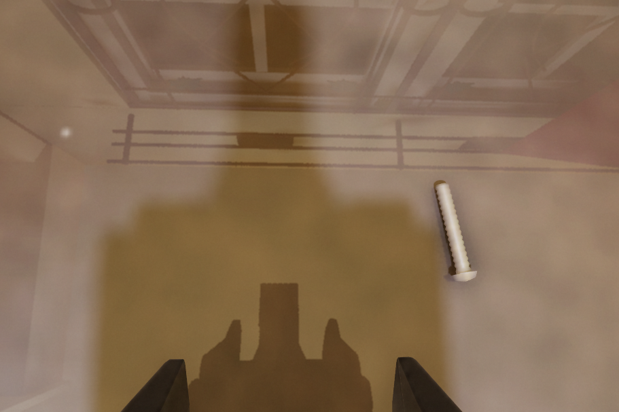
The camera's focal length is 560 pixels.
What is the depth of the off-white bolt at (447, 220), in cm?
17.4
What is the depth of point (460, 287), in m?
0.180
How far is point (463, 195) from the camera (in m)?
0.187
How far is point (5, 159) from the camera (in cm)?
18.2
